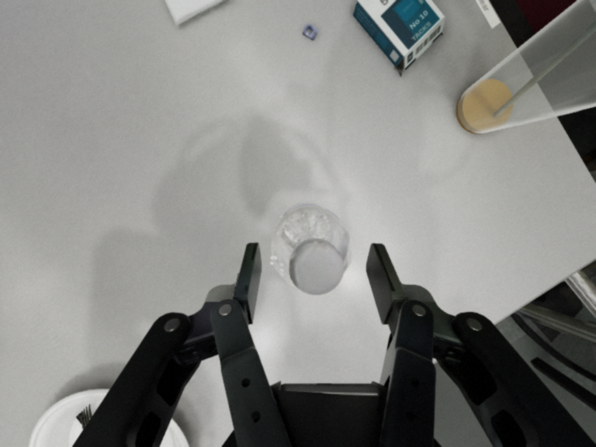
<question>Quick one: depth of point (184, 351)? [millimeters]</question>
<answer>Roughly 91 mm.</answer>
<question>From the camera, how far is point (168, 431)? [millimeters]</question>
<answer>Close to 352 mm.</answer>
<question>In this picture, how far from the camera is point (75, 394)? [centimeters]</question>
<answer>Estimated at 31.8 cm.</answer>
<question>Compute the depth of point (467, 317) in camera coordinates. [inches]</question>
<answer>I'd say 3.6 in.</answer>
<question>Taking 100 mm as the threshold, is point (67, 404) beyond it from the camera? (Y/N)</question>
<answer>Y</answer>
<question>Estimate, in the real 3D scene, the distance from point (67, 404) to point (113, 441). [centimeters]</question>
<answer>Estimated: 41.3 cm.</answer>
